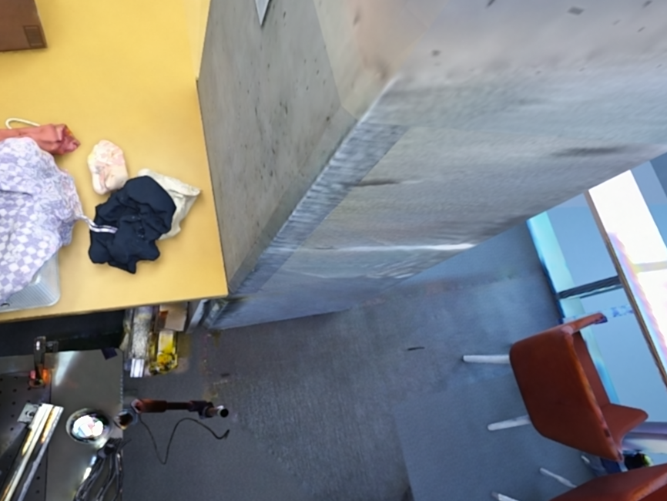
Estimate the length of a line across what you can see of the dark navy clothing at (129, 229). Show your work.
Physical size ≈ 26.8 cm
Edges: (119, 268), (144, 175)
Apparent size = sqrt((144 - 119)^2 + (268 - 175)^2) = 96 px
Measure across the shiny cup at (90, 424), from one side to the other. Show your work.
Physical size ≈ 7.2 cm
Edges: (90, 408), (90, 443)
Apparent size = 443 - 408 = 35 px
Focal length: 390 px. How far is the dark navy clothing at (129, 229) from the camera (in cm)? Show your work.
Depth = focal length * physical size / apparent size = 390 * 26.8 / 96 = 108.9 cm
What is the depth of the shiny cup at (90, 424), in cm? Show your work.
Depth = focal length * physical size / apparent size = 390 * 7.2 / 35 = 80.2 cm
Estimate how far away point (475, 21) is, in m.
0.366
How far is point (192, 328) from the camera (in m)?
1.698
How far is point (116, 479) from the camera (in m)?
0.835
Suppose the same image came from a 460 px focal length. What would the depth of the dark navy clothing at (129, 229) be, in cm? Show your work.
Depth = focal length * physical size / apparent size = 460 * 26.8 / 96 = 128.4 cm
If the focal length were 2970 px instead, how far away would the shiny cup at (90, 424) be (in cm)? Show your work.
Depth = focal length * physical size / apparent size = 2970 * 7.2 / 35 = 611.0 cm
